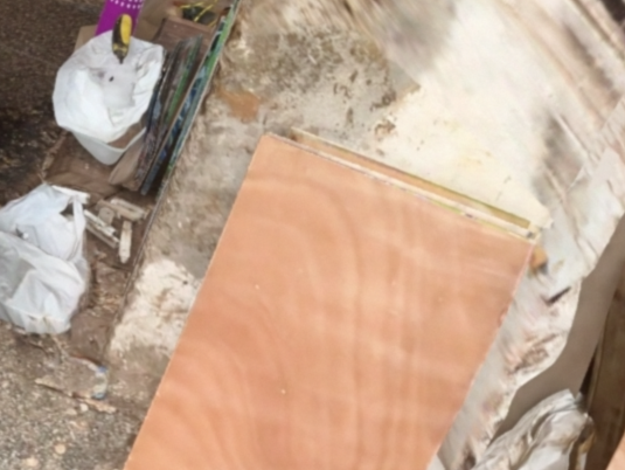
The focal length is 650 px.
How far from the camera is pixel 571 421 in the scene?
0.747m

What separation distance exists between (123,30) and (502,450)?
0.914m

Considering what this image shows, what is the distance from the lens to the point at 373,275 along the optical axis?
2.060 feet

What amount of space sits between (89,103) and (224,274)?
21.92 inches

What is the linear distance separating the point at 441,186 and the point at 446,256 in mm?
70

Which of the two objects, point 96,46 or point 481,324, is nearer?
point 481,324

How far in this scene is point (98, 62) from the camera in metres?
1.060

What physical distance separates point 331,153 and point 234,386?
0.803 ft

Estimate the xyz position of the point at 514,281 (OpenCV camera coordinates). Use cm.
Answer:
(21.1, 5.2, 65.9)

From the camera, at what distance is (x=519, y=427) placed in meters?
0.859

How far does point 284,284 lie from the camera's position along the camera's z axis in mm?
614

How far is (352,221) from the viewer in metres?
0.612

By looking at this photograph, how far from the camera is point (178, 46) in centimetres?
98.0

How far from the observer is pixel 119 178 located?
988 millimetres

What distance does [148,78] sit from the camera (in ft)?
3.320

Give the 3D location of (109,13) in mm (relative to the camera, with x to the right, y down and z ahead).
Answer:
(-379, -416, 1129)

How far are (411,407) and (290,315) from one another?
172 mm

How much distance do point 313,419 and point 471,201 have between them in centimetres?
27.0

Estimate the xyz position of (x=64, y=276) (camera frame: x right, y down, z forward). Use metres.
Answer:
(-0.313, 0.059, 0.789)
